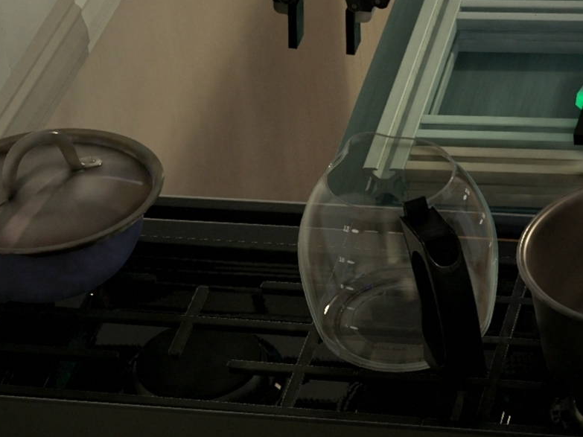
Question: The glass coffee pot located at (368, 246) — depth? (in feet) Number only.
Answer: 6.4

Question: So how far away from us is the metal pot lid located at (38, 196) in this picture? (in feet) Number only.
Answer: 6.9

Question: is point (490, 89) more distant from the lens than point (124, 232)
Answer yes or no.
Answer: Yes.

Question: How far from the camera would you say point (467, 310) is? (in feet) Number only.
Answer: 6.3

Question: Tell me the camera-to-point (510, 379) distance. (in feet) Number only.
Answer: 6.9

